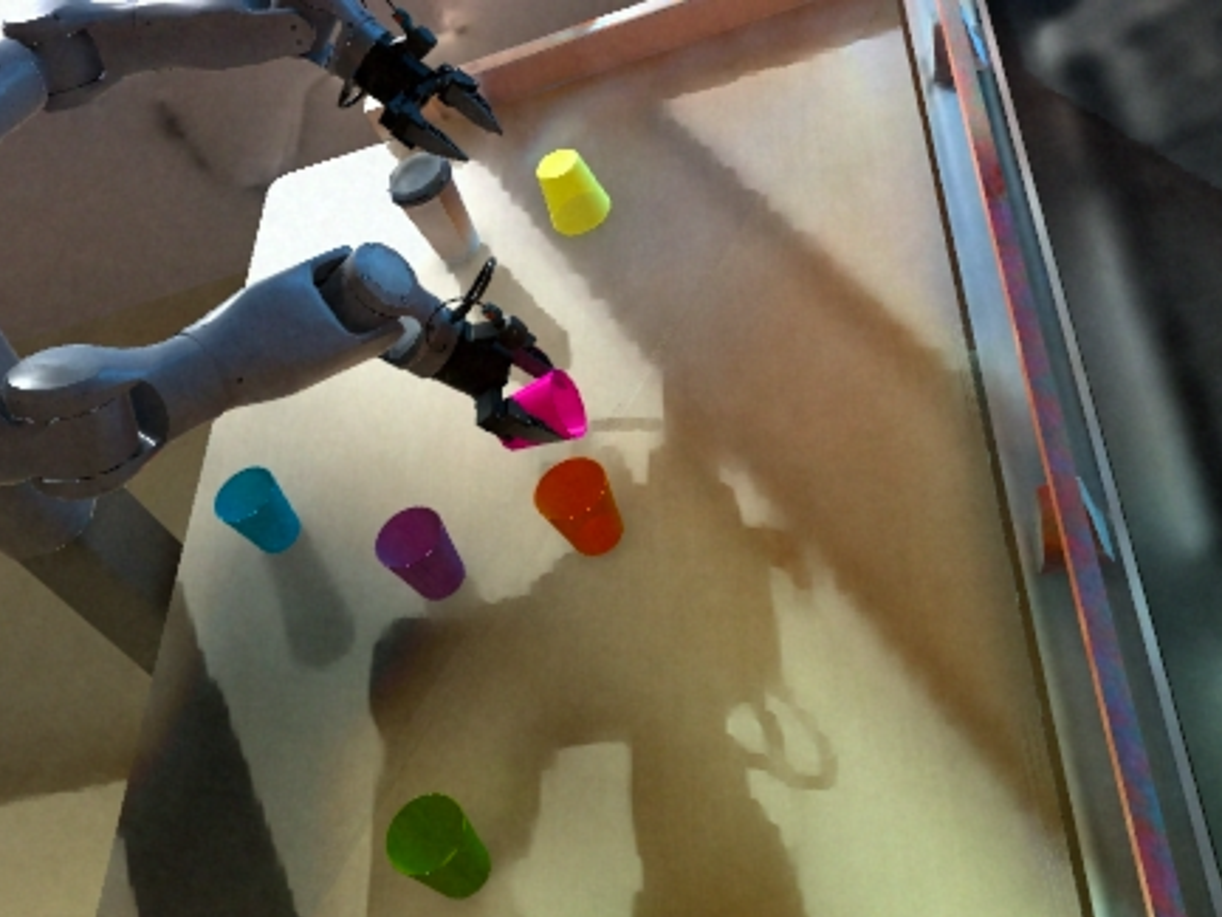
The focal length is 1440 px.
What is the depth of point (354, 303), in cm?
137.6
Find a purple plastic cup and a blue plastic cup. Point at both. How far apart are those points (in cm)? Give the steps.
Purple plastic cup: at (407, 537), depth ≈ 151.1 cm
Blue plastic cup: at (275, 526), depth ≈ 161.0 cm
Difference across the image ≈ 15.7 cm
Depth difference = 161.0 - 151.1 = 9.9 cm
Total distance = sqrt(difference across the image^2 + depth difference^2) = sqrt(15.7^2 + 9.9^2) = 18.6 cm
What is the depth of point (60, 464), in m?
1.22
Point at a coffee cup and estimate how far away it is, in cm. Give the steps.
Position in the image: (427, 210)
Edges: (402, 161), (476, 248)
Size in the image = sqrt((476 - 402)^2 + (248 - 161)^2) = 114 px
Physical size ≈ 14.2 cm
Depth = focal length * physical size / size in the image = 1440 * 14.2 / 114 = 179.4 cm
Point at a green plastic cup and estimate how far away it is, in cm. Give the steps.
Position in the image: (438, 836)
Edges: (407, 804), (463, 896)
Size in the image = sqrt((463 - 407)^2 + (896 - 804)^2) = 108 px
Physical size ≈ 9.5 cm
Depth = focal length * physical size / size in the image = 1440 * 9.5 / 108 = 126.7 cm
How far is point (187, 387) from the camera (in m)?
1.26
